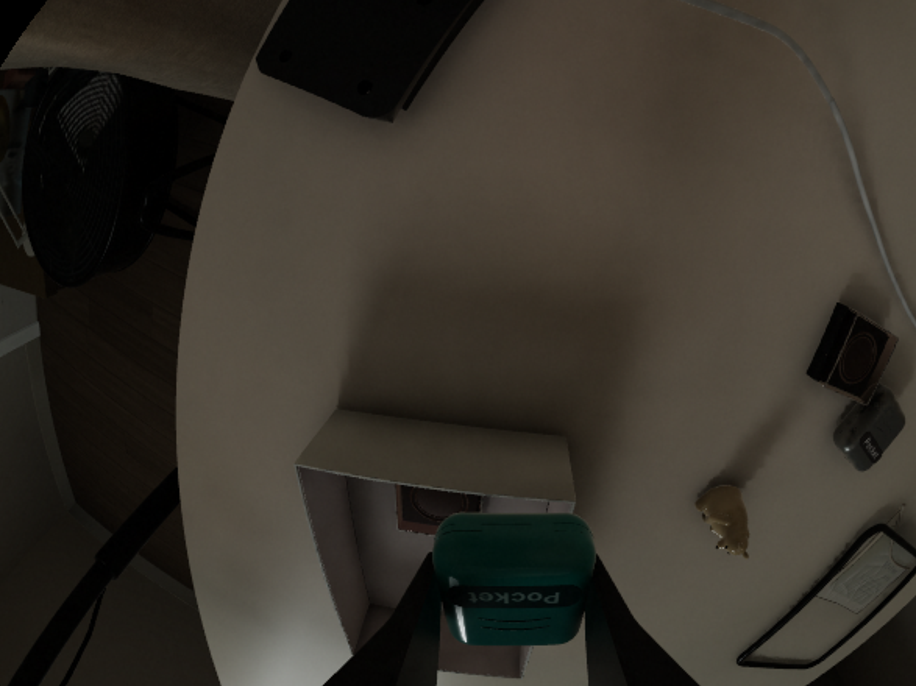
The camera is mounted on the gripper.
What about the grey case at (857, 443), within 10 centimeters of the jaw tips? no
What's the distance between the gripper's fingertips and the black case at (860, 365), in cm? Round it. 19 centimeters
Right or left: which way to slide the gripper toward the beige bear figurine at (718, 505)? right
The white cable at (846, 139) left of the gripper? no
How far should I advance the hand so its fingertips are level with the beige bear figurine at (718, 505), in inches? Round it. 3 inches
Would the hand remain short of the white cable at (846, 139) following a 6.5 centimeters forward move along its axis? no
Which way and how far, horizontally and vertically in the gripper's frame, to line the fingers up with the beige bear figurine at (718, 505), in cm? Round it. 11 centimeters to the right; 3 centimeters down
